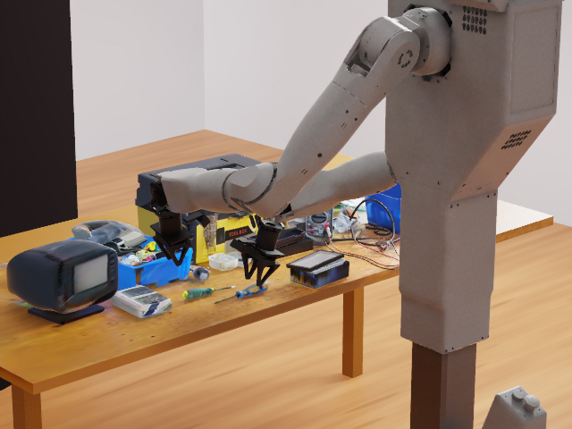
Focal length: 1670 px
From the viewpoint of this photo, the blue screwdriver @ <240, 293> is 440 cm away.
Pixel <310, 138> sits 373 cm from the camera.
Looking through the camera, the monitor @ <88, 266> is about 421 cm away.
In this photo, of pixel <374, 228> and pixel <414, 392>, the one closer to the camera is pixel <414, 392>.
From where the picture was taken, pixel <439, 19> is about 380 cm away.
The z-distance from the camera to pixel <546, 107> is 381 cm.
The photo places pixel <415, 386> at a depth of 418 cm.
